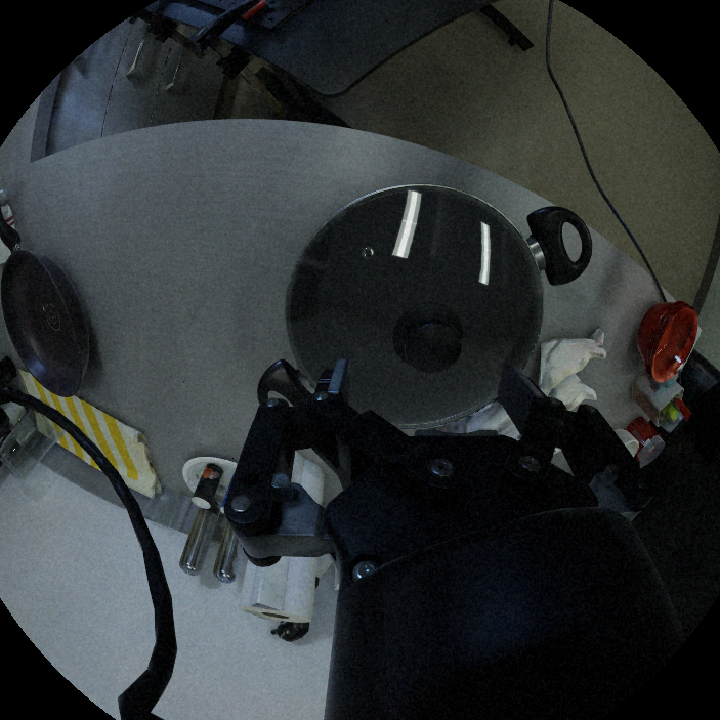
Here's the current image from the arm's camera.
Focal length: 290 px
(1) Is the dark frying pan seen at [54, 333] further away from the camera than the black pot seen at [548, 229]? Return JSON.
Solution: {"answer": true}
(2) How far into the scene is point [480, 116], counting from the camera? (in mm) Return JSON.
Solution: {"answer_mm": 862}
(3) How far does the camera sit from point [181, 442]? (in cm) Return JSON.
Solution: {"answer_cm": 50.1}
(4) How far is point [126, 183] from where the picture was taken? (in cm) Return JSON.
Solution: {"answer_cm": 25.8}
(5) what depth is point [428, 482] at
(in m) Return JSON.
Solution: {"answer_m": 0.064}
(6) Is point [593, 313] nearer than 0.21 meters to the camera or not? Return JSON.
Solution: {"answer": false}
